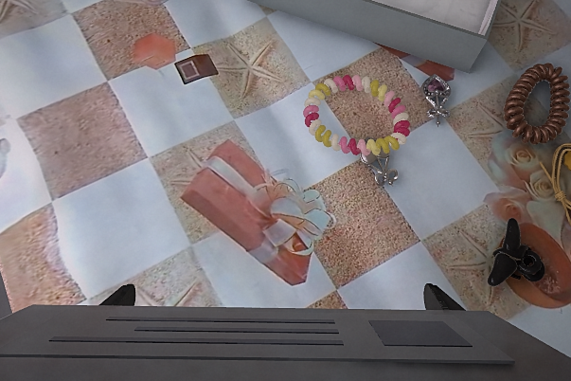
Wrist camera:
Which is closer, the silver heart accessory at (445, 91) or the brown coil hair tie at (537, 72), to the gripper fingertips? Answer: the silver heart accessory
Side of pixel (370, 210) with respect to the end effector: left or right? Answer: right
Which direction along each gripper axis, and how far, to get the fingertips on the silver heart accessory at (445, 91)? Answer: 115 millimetres to the right, 16 millimetres up, 197 millimetres forward
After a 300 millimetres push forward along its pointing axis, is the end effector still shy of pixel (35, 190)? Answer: no
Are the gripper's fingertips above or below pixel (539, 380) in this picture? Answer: above
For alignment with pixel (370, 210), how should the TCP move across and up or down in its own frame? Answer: 59 millimetres to the right, 50 millimetres down
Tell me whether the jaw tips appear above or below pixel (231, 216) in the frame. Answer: below
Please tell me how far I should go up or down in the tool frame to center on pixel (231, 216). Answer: 50 millimetres down
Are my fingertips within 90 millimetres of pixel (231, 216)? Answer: no
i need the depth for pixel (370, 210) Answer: 320 millimetres
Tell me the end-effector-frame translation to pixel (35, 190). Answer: 158 millimetres to the left, 34 millimetres down, 140 millimetres forward
